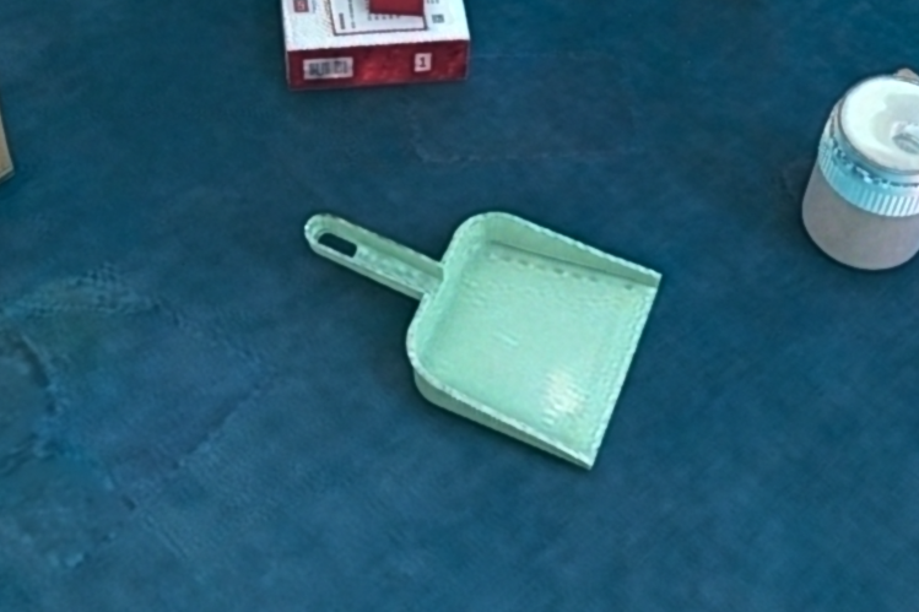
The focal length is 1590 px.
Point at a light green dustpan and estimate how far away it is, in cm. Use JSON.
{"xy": [531, 290], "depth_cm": 84.9}
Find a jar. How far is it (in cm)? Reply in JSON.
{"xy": [845, 227], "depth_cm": 85.0}
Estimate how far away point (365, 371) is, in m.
0.813
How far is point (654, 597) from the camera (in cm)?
74.7
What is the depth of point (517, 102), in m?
0.933
